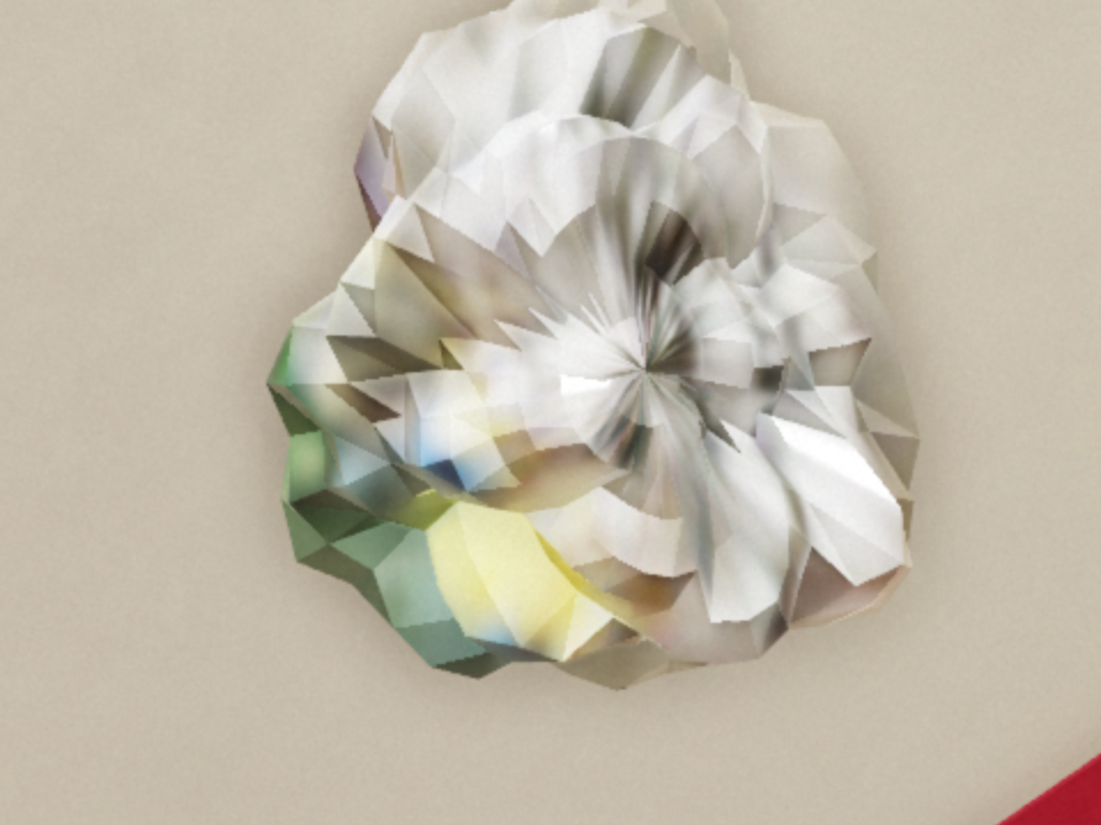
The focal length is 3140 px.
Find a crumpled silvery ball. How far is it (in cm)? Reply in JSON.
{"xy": [536, 334], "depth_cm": 23.3}
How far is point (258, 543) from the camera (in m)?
0.255
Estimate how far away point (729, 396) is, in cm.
23.7
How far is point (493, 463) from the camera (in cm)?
23.3
